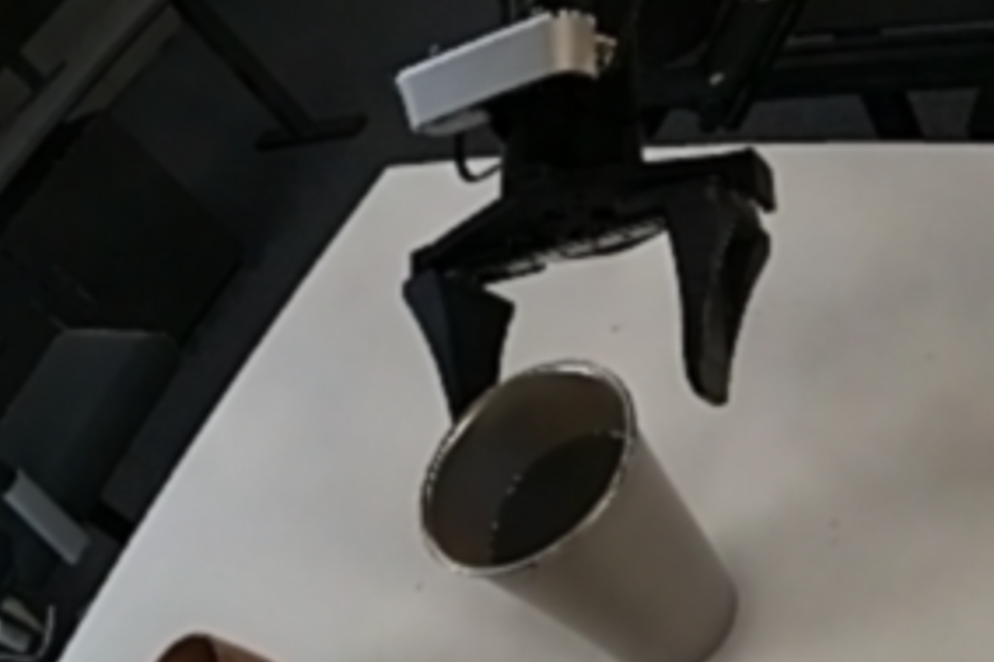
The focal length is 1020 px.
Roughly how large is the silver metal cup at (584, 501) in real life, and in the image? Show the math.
Physical span ≈ 13.3 cm
Endpoints: (451, 427), (734, 585)
Apparent span = √((734 − 451)² + (585 − 427)²) = 324 px
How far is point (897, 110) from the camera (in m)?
0.826
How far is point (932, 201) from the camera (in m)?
0.499
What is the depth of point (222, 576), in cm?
64.1
